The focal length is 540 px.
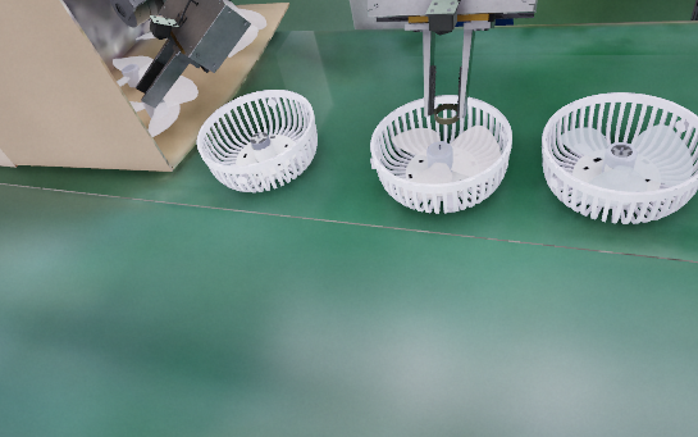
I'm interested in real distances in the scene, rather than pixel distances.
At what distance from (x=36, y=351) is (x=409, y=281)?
1.401 feet

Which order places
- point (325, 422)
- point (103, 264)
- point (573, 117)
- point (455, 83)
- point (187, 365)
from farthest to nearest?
point (455, 83), point (103, 264), point (573, 117), point (187, 365), point (325, 422)

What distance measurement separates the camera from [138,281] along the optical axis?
0.64 metres

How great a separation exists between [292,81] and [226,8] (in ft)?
0.70

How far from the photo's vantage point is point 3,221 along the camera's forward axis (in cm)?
77.1

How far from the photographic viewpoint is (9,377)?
0.58 meters

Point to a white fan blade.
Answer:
(660, 158)

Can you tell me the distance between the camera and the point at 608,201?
21.01 inches

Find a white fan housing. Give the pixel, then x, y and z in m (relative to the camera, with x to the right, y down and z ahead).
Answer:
[457, 183], at (0.114, -0.036, 0.567)

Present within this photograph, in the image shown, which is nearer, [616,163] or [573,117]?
[616,163]

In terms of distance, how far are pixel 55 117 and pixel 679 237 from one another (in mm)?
771

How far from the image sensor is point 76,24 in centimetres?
58.9

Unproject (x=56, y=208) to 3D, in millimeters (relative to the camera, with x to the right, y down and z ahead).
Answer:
(-423, -15, 768)

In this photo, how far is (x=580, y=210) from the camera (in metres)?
0.57

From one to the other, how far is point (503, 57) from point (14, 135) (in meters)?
0.74

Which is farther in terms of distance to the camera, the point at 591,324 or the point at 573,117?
the point at 573,117

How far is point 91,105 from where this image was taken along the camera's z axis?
69.0 cm

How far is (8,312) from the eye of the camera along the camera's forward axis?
25.57 inches

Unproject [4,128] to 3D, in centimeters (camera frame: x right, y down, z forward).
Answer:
(-51.0, -13.3, 78.0)
